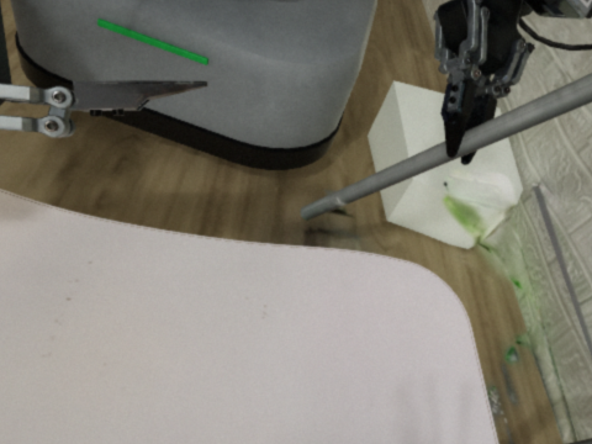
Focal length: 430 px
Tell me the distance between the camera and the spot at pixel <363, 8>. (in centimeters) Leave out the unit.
75.2
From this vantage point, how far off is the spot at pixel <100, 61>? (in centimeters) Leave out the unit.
62.8
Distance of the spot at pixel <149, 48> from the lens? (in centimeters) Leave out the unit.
59.4
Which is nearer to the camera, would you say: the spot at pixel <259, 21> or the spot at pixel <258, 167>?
spot at pixel <259, 21>
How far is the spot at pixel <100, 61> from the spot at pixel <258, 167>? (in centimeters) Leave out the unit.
28.2
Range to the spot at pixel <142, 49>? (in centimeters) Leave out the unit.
59.9
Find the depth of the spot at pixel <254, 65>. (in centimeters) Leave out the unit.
58.6
